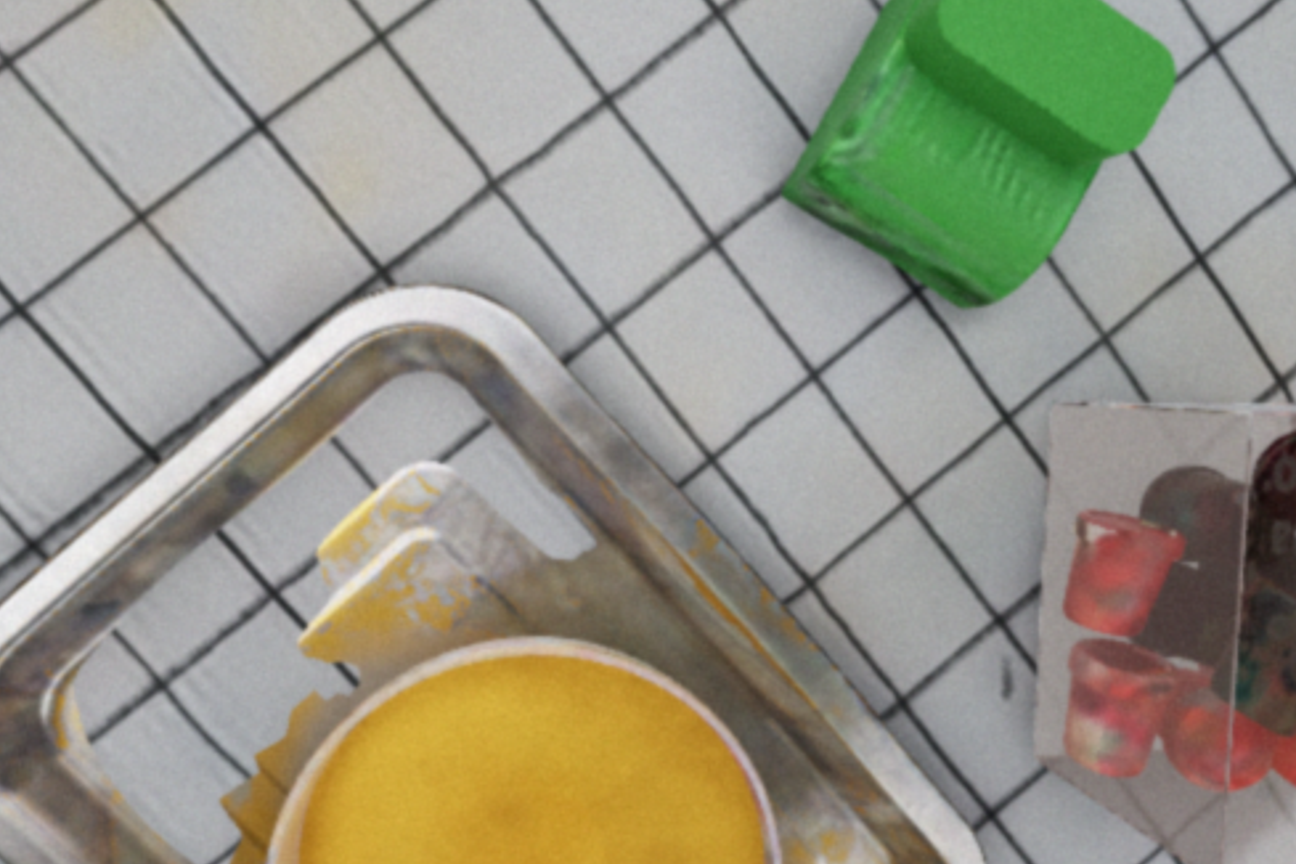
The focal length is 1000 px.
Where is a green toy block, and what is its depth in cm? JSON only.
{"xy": [1042, 96], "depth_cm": 23.0}
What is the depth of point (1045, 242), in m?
0.255
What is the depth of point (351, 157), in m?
0.261
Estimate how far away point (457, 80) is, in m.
0.264
